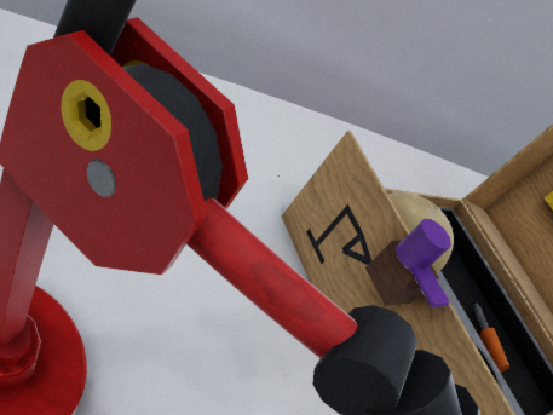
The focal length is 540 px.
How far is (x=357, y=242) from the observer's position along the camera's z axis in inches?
13.23

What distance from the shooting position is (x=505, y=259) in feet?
1.462

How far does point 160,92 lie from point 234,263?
0.133 feet

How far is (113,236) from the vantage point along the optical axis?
0.124 meters

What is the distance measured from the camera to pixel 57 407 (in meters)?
0.216

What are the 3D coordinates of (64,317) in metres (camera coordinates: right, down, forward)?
(-0.106, 0.053, 0.248)

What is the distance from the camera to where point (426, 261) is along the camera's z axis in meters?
0.266

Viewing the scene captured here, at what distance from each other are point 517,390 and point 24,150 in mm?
390

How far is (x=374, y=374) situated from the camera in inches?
4.34

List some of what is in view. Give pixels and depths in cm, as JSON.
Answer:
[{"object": "lamp stem", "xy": [151, 166], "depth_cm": 10.9}]

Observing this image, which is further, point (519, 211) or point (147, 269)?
point (519, 211)

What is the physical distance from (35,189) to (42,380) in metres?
0.129

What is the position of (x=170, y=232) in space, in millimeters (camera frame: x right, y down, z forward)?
(-23, 5, 115)

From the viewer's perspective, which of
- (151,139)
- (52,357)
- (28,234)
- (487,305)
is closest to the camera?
(151,139)

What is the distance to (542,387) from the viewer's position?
1.280ft

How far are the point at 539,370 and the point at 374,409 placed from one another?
0.353 m

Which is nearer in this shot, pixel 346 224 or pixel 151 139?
pixel 151 139

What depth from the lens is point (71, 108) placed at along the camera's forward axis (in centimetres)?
11.4
